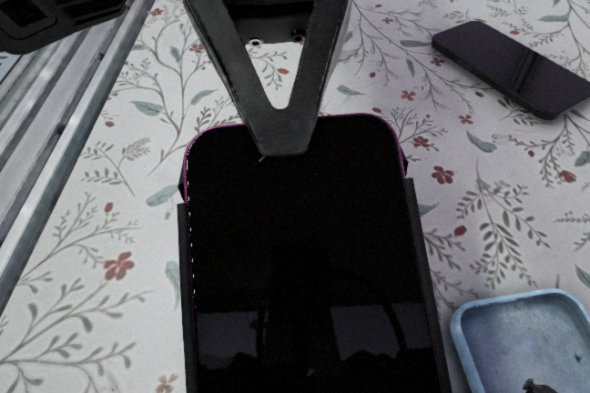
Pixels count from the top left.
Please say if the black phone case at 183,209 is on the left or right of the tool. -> left
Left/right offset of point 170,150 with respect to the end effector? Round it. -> 12 cm left
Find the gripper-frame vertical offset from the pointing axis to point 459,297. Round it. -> 5 cm down
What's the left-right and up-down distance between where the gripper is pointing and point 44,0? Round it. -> 10 cm left and 10 cm up
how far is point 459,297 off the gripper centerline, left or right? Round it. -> 8 cm right
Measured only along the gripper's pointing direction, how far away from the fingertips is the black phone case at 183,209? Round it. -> 4 cm
